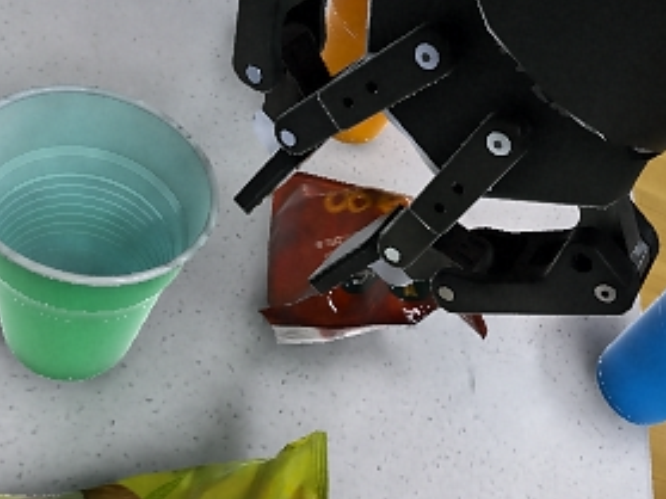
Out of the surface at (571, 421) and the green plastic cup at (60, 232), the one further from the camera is the surface at (571, 421).
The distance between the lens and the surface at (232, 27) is 551 mm.
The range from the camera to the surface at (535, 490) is 423 mm.
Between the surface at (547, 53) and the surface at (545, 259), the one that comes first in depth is the surface at (547, 53).
